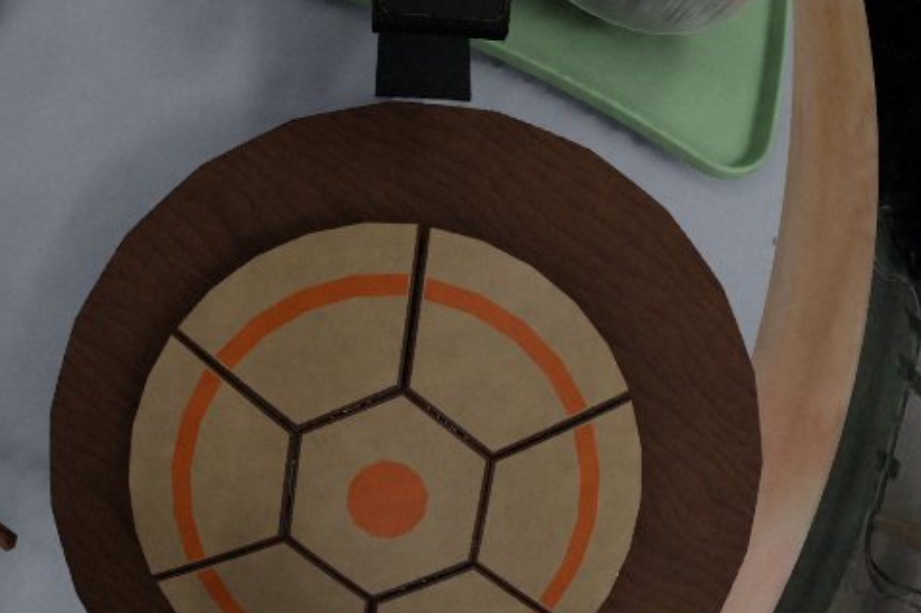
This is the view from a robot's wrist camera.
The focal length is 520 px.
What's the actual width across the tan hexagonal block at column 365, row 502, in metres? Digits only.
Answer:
0.050
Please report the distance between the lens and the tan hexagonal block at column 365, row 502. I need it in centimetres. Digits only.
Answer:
11.3
